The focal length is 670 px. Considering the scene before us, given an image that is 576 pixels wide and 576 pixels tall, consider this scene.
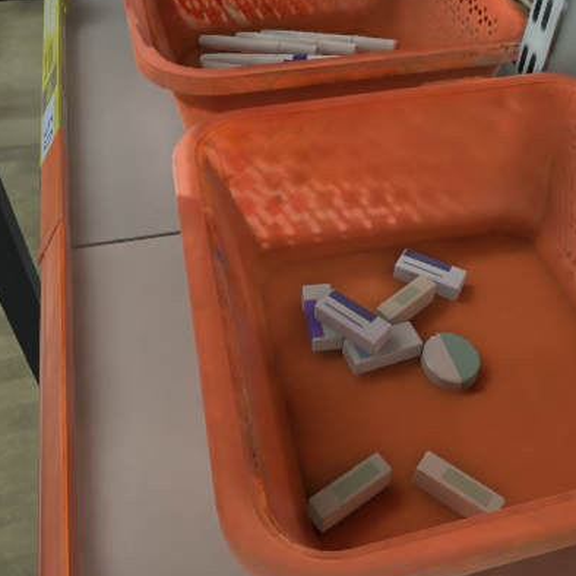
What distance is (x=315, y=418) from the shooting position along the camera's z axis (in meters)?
0.339

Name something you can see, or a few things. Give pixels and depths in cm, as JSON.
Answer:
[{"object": "beige eraser", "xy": [405, 300], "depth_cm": 37.1}]

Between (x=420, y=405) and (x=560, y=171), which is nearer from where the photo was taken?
(x=420, y=405)

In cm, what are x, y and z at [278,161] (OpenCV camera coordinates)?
(-0.5, -6.9, 36.8)

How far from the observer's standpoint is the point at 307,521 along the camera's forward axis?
301mm

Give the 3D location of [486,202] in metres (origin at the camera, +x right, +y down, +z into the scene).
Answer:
(0.125, -0.054, 0.416)

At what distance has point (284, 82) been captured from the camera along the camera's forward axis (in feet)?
1.247

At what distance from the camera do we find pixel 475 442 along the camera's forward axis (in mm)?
328

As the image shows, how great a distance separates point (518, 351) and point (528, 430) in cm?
5.0

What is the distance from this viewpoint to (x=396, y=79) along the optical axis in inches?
16.39

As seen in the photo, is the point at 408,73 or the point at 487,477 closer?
the point at 487,477

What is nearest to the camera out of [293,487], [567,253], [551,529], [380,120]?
[551,529]

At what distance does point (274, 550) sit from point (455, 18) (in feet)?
1.404

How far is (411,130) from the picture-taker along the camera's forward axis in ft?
1.226

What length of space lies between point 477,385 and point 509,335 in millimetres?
41

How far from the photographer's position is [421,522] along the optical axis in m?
0.301

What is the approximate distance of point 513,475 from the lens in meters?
0.315

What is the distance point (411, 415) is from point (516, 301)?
10.5cm
